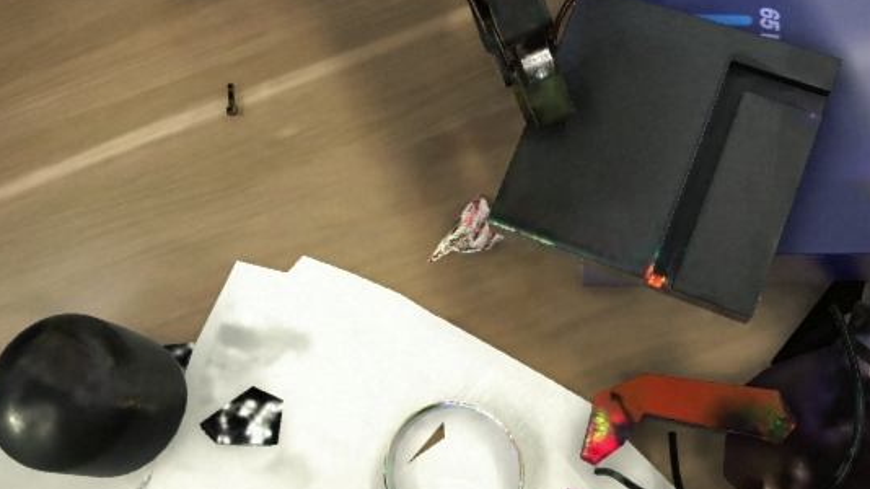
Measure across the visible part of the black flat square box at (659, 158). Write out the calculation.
Physical span ≈ 15.5 cm
Endpoints: (616, 276), (710, 19)
Span in the image = √((710 - 616)² + (276 - 19)²) = 274 px
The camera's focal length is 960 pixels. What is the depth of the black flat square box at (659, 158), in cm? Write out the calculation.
Distance from the camera = focal length · physical span / span in the image = 960 · 15.5 / 274 = 54.3 cm
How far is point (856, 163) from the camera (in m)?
0.520
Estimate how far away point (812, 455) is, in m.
0.540
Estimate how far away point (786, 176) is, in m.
0.504
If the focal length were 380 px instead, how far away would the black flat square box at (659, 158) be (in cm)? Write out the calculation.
Distance from the camera = focal length · physical span / span in the image = 380 · 15.5 / 274 = 21.5 cm
